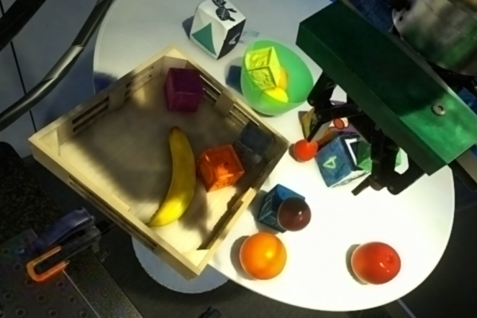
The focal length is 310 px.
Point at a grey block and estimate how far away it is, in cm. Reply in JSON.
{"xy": [251, 150], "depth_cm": 52.6}
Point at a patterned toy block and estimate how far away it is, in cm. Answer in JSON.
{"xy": [226, 25], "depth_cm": 59.3}
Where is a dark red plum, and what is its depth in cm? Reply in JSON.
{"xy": [294, 213], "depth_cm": 45.9}
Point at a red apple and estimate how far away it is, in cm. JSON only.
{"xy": [378, 257], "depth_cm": 52.9}
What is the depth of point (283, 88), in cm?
63.9
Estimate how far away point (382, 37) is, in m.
0.21
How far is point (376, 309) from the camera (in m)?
1.86
